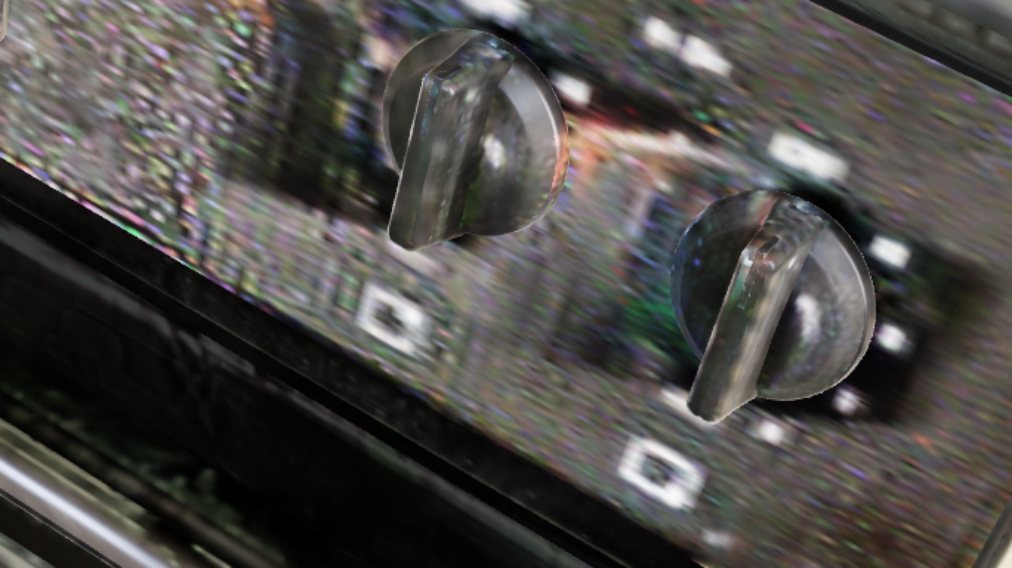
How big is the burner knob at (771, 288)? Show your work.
True size ≈ 4.4 cm
Edges: (756, 189), (788, 400)
Size in the image = sqrt((788 - 756)^2 + (400 - 189)^2) = 213 px
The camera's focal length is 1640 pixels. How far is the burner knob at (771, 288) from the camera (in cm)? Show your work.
Distance = focal length * true size / size in the image = 1640 * 4.4 / 213 = 33.9 cm
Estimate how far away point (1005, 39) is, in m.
0.296
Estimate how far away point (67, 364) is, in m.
0.540
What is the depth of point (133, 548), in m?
0.507
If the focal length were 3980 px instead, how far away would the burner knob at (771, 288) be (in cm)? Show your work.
Distance = focal length * true size / size in the image = 3980 * 4.4 / 213 = 82.2 cm
